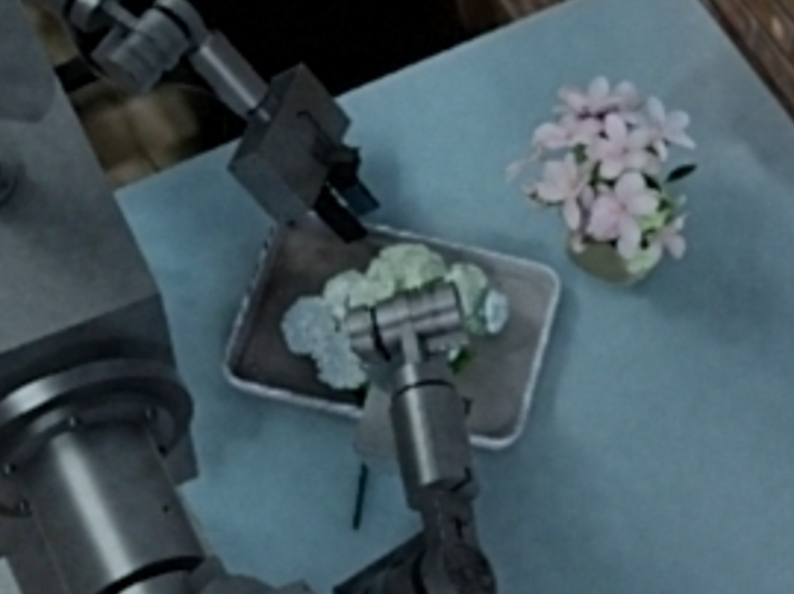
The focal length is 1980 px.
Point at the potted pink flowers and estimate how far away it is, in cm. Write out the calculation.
Pixel: (619, 239)
Edge pixels: (538, 129), (682, 224)
Size in pixels = sqrt((682 - 538)^2 + (224 - 129)^2) = 173 px
Physical size: about 18.2 cm
Distance = focal length * physical size / size in pixels = 1980 * 18.2 / 173 = 208.3 cm
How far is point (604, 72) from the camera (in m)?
2.278
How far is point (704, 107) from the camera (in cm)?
227.0
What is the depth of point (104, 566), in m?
1.302
